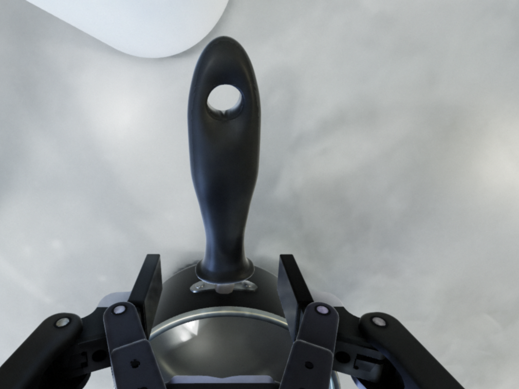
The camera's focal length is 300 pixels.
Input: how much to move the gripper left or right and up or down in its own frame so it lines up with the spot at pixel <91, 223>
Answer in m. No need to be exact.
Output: The alignment correction needed for the spot at pixel <91, 223> in gripper coordinates is 0.11 m to the left and 0.02 m down.
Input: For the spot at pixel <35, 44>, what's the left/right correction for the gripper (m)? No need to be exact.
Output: Relative to the jaws, the side-to-side position of the spot at pixel <35, 44> is 0.14 m to the left.
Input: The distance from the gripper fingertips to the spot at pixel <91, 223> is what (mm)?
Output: Distance from the claw tips to the spot at pixel <91, 223> is estimated at 157 mm.
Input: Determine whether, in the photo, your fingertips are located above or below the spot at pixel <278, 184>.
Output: The fingertips appear below the spot at pixel <278, 184> in the photo.
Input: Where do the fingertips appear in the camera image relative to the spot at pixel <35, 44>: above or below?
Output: In the camera image, the fingertips are below the spot at pixel <35, 44>.
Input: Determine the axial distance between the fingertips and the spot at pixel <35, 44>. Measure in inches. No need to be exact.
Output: To be level with the spot at pixel <35, 44>, the gripper must still advance 4 in.
